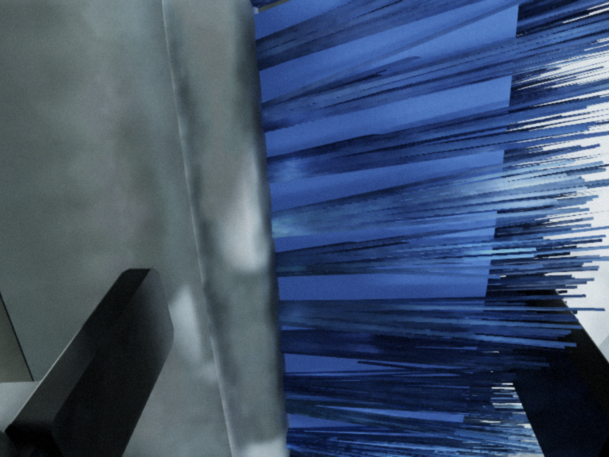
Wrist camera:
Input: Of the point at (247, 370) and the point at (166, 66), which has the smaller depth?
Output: the point at (247, 370)
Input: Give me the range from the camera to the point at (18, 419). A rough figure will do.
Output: 6 centimetres
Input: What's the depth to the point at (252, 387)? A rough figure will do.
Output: 7 centimetres
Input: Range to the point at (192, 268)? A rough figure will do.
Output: 12 centimetres
